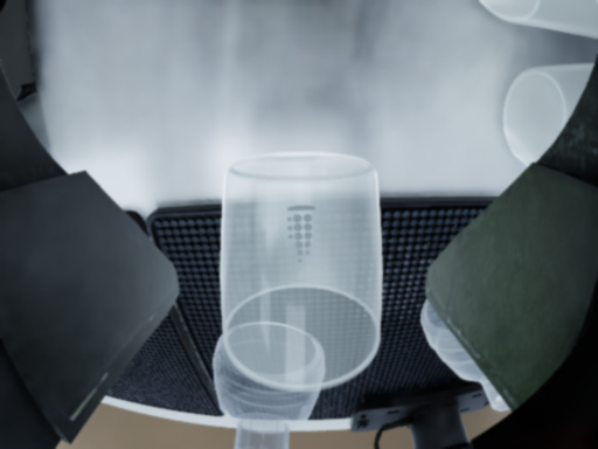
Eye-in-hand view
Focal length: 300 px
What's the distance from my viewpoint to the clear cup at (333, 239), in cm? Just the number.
10.4
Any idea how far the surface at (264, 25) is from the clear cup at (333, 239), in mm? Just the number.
118
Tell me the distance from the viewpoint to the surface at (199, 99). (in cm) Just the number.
15.1
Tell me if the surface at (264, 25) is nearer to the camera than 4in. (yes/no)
no
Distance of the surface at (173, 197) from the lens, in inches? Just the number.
7.1
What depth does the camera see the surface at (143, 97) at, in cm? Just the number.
14.9
